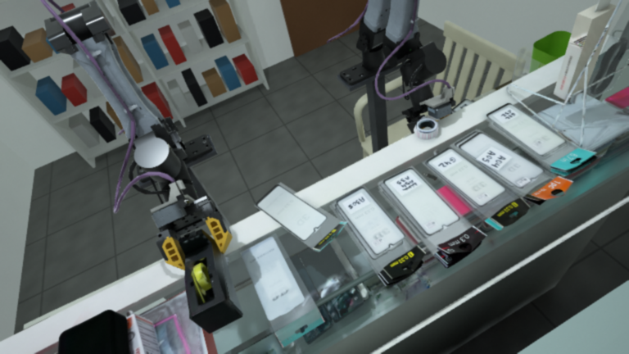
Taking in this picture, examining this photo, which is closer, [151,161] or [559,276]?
[151,161]

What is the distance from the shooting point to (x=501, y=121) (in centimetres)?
81.6

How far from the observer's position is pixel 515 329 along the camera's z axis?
1.520 metres

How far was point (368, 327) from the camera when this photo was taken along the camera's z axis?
829mm

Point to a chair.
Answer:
(503, 57)

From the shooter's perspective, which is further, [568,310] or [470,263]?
[568,310]

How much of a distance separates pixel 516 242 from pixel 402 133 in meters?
0.964

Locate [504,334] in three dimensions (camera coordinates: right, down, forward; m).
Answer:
(0.811, 0.671, 1.516)

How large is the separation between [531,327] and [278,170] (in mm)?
1619

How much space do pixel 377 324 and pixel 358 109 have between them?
1095mm

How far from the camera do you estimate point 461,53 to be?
1.551 m

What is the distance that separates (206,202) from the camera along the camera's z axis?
24.41 inches

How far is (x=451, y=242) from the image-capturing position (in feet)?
2.099

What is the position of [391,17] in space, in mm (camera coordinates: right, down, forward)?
(176, -367, 820)

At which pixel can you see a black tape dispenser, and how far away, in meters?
[206, 315], 0.509 meters

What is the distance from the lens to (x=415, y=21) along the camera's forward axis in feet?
2.673

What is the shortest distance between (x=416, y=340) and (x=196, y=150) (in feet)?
2.867

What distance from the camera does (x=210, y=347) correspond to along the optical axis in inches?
23.07

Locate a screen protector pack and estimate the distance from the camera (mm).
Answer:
(282, 206), 781 mm

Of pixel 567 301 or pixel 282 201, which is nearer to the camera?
pixel 282 201
